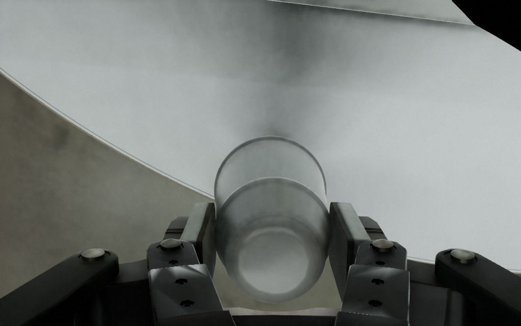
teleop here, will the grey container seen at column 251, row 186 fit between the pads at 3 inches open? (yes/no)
yes

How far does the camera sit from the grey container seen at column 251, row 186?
approx. 16.8 centimetres

